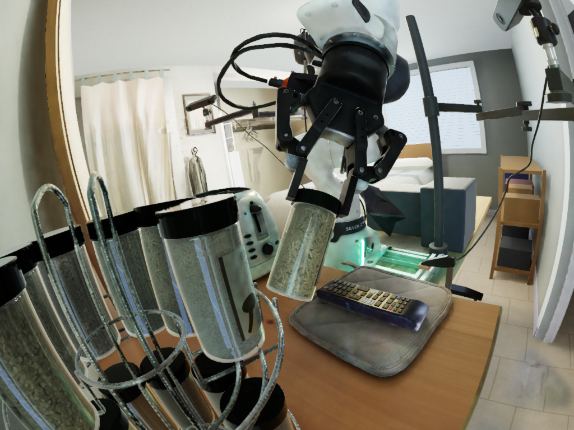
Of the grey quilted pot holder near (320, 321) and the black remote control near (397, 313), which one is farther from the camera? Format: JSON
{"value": "grey quilted pot holder"}

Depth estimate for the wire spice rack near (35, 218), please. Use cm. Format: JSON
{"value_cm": 6.2}

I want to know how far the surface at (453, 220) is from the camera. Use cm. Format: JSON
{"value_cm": 68.8}

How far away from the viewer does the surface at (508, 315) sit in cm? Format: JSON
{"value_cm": 112.9}

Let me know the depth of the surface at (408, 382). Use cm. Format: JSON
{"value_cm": 22.0}

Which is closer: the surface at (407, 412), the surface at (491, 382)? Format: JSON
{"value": "surface at (407, 412)"}

